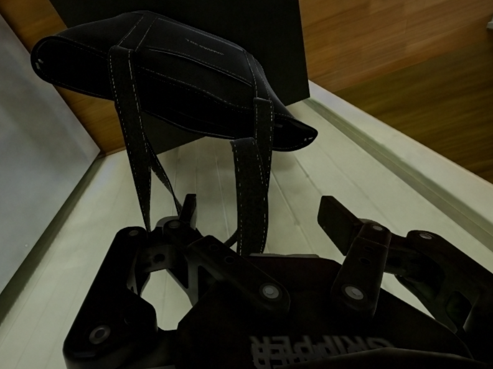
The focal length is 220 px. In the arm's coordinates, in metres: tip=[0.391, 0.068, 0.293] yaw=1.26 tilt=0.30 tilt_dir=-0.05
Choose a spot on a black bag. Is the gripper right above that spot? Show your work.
Black bag: pixel (149, 50)
Going straight down, the gripper lands at: (221, 96)
Gap right in the image: about -0.118 m
Gap up in the image: about 0.064 m
Image right, in the arm's axes = (cos(yaw), sin(yaw)) = (cos(1.26), sin(1.26)) = (0.306, 0.952)
Image up, in the arm's axes = (-sin(yaw), cos(yaw)) = (-0.952, 0.306)
Move = gap right * image right + gap up * image up = -0.118 * (0.306, 0.952) + 0.064 * (-0.952, 0.306) = (-0.097, -0.093) m
Target = tip + move = (0.391, 0.068) + (-0.097, -0.093) = (0.294, -0.025) m
Distance to move = sqrt((-0.097)^2 + (-0.093)^2) = 0.134 m
Lined up (within 0.02 m)? 0.134 >= 0.02, so no
